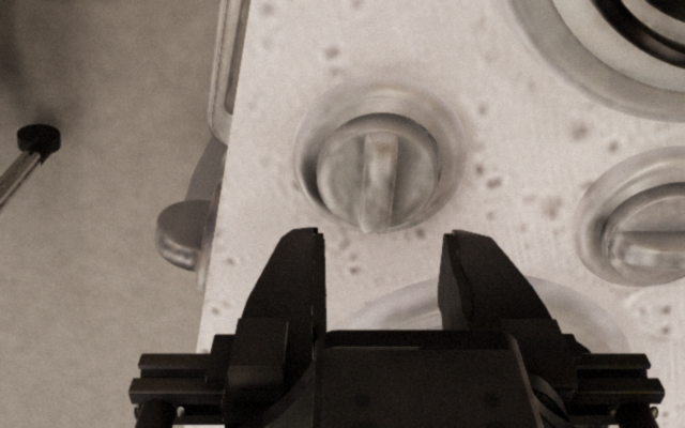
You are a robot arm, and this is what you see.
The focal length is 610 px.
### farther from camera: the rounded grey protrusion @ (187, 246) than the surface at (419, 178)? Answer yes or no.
yes

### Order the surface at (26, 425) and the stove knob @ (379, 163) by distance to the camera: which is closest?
The stove knob @ (379, 163) sits closer.

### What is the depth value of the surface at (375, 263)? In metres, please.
The camera is 0.214 m from the surface at (375, 263).

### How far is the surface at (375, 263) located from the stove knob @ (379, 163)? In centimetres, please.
5.6 cm

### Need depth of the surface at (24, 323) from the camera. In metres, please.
1.081 m from the camera.

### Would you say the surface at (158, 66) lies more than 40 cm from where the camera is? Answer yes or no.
yes

